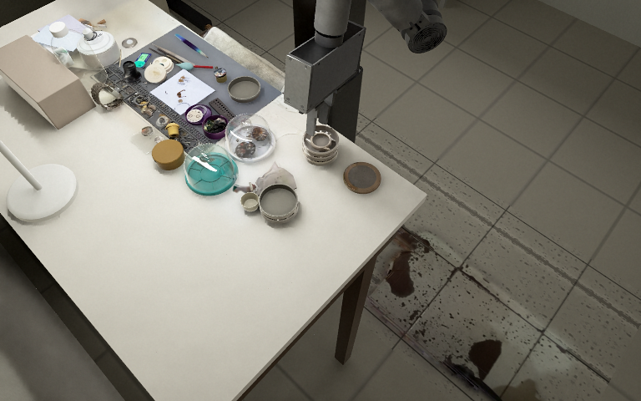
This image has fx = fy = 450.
### So how far away from us is the shallow round container seen at (245,84) in this picture?
(A) 0.642 m
(B) 0.970 m
(B) 0.970 m

### Give the 3D distance separating the shallow round container seen at (245,84) and the beige box seen at (34,73).
(A) 0.405 m
(B) 0.810 m
(A) 0.405 m

### From where this photo was taken, how far away is the point at (143,119)?
(A) 0.436 m
(B) 0.919 m
(C) 0.207 m
(B) 0.919 m

### Tell me the distance from the viewpoint to the beige box seen at (34,73).
(A) 0.875 m
(B) 1.744 m
(A) 0.875 m

### does the round grey container seen at (283,200) sit closer to the lens than the grey work mat seen at (167,44) does
(A) Yes
(B) No
(A) Yes

### Depth estimate for the point at (358,188), please.
(A) 0.826 m
(B) 0.420 m
(C) 0.213 m
(A) 0.826 m

### For this image, determine the depth of the point at (72,395).
(A) 0.635 m
(B) 1.073 m
(C) 0.375 m
(D) 1.815 m
(B) 1.073 m

### Going by depth from the camera, is the point at (332,169) the nearer one relative to the point at (266,312)?
(A) Yes
(B) No
(B) No

